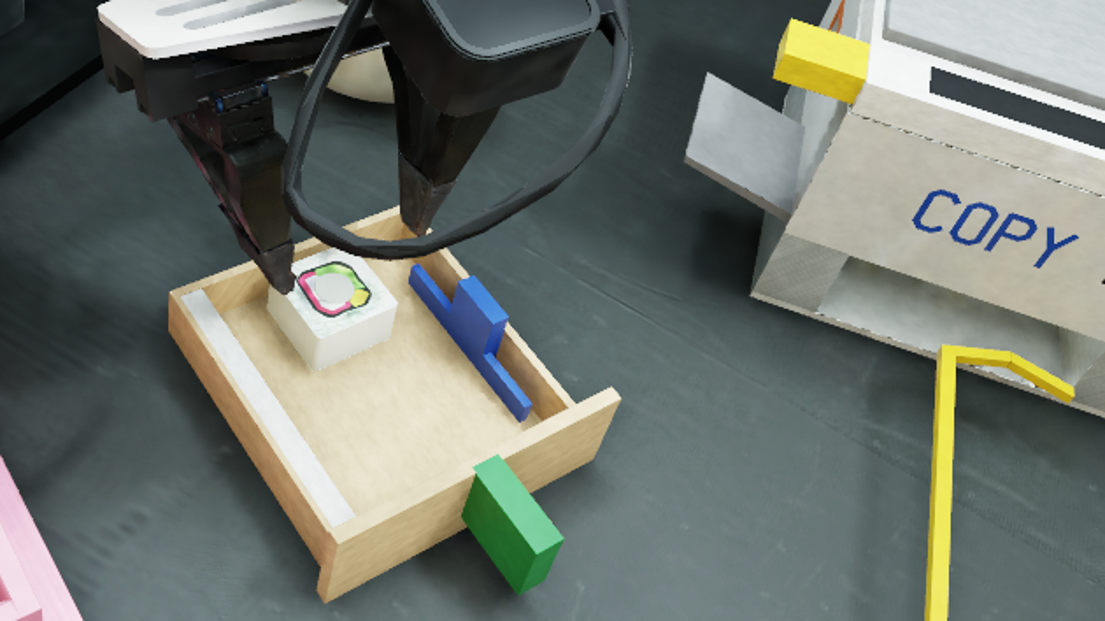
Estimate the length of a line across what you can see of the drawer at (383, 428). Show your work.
Physical size ≈ 13.8 cm
Opposite edges: (237, 438), (613, 414)
Size in the image = √((613 − 237)² + (438 − 414)²) = 377 px
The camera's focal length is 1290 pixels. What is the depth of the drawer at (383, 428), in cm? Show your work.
Distance = focal length × physical size / size in the image = 1290 × 13.8 / 377 = 47.2 cm
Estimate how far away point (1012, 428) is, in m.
0.552
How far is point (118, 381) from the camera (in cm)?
48.9
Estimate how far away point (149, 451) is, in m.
0.471
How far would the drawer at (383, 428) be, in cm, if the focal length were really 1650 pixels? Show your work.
Distance = focal length × physical size / size in the image = 1650 × 13.8 / 377 = 60.4 cm
